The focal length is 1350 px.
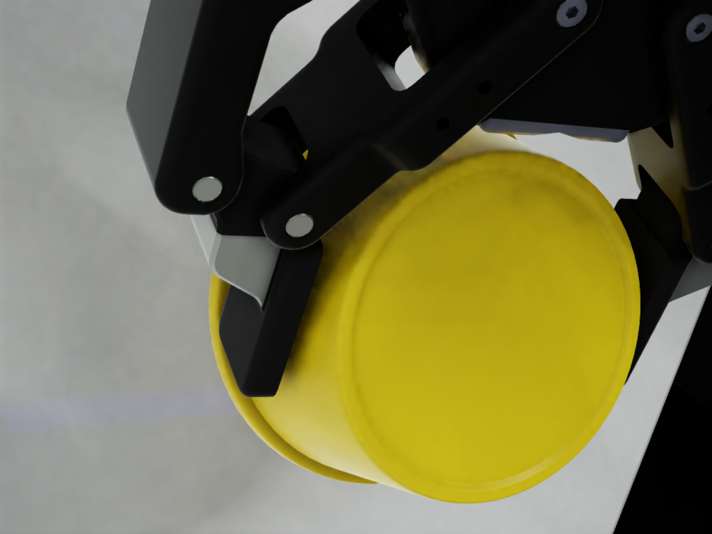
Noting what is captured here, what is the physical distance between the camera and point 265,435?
284 millimetres

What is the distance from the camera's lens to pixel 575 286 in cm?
26.9

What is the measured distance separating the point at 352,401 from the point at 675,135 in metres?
0.08

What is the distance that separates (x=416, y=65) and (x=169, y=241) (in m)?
0.11

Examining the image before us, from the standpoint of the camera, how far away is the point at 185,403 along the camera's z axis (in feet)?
1.19

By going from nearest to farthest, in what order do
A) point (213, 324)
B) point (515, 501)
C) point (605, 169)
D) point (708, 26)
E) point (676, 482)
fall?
point (708, 26)
point (213, 324)
point (515, 501)
point (605, 169)
point (676, 482)

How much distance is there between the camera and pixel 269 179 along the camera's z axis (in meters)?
0.23

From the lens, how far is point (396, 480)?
257mm

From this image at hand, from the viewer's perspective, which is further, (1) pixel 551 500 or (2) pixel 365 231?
(1) pixel 551 500

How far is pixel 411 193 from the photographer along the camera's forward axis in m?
0.25

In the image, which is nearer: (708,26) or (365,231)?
(708,26)

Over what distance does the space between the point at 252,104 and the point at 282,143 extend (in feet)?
0.56

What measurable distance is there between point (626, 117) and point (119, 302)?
17.1cm

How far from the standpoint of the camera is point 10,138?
1.211ft

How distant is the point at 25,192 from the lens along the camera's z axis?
36.6 centimetres

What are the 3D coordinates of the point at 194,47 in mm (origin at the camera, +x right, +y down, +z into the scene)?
(-24, -33, 202)

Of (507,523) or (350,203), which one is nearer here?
(350,203)

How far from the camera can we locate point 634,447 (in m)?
0.42

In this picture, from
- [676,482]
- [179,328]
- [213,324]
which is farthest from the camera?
[676,482]

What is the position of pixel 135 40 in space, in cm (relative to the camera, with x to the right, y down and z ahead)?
(-6.4, -6.6, 39.5)

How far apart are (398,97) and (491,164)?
0.126ft

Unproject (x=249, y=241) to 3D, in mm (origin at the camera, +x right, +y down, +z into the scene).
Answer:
(-18, -4, 235)

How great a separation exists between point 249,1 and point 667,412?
62.5 centimetres
